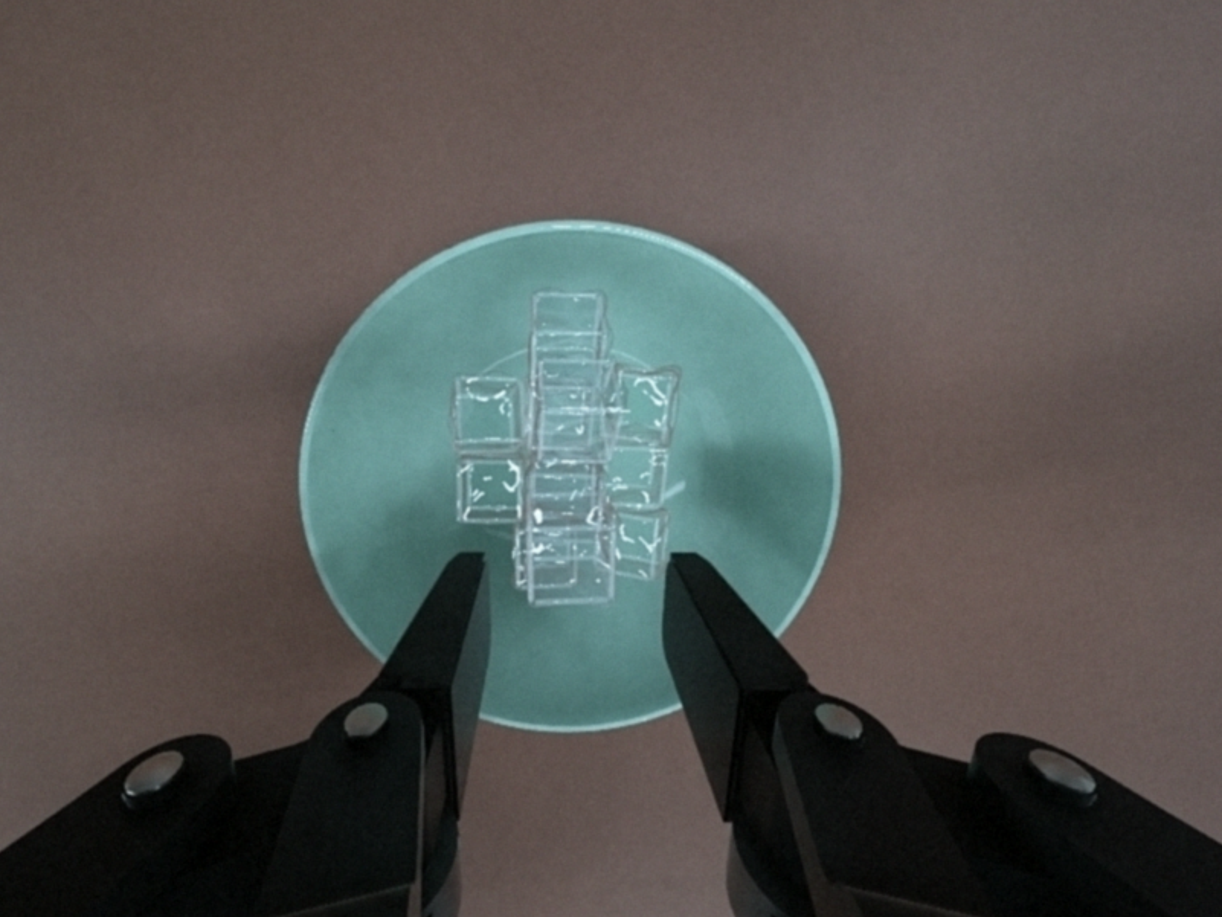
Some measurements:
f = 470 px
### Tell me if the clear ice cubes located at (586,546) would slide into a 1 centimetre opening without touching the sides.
No.

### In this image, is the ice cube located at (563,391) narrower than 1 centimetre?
No.

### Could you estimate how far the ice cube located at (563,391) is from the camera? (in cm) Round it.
11

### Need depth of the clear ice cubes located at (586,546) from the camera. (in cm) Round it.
10

